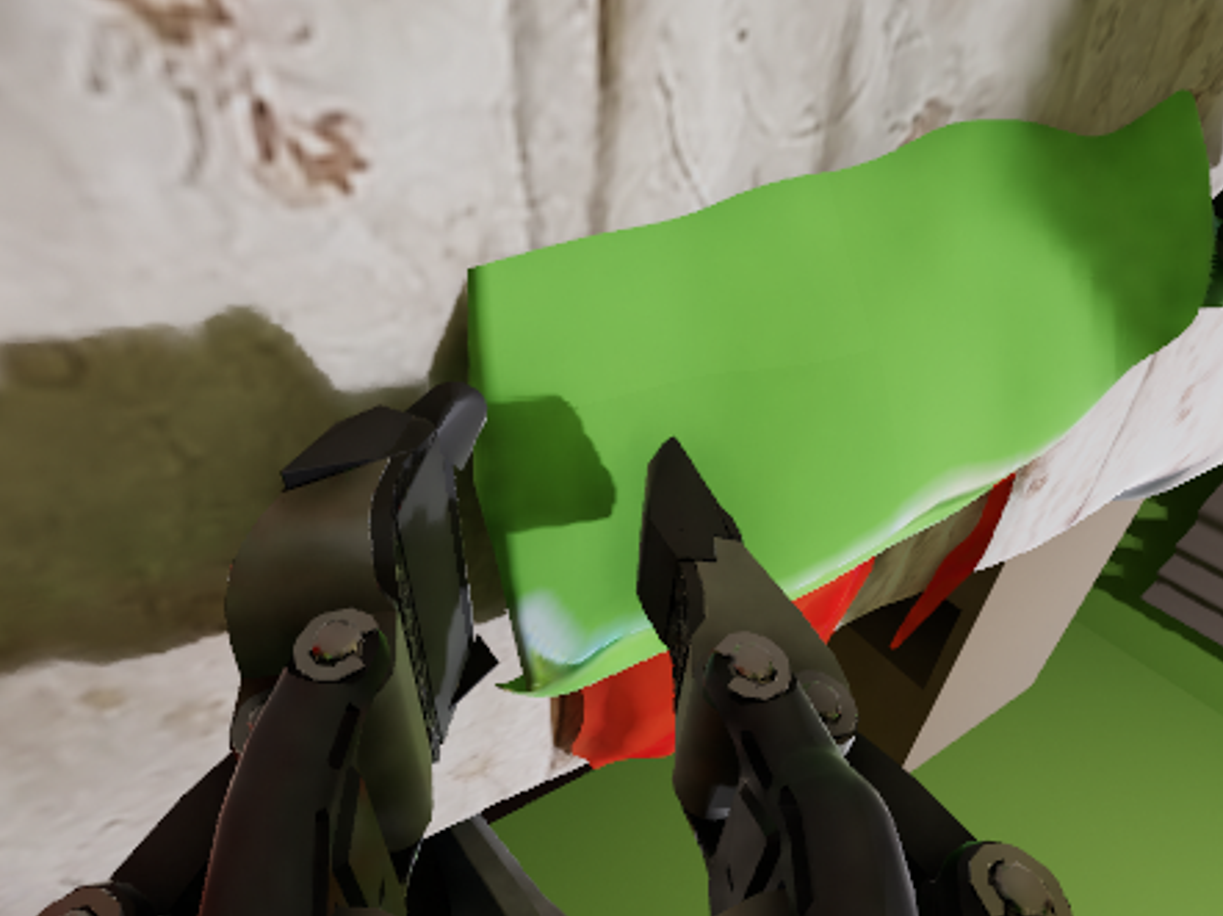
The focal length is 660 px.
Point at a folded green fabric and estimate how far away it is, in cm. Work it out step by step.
Position in the image: (864, 369)
Endpoints: (786, 177), (895, 542)
Apparent span = sqrt((895 - 786)^2 + (542 - 177)^2) = 381 px
Real span: about 9.0 cm
Depth = focal length * real span / apparent span = 660 * 9.0 / 381 = 15.6 cm
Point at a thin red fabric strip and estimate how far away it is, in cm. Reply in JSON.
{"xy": [986, 527], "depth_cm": 31.1}
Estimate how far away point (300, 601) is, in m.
0.078
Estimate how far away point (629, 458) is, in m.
0.135
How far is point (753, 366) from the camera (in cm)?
14.3
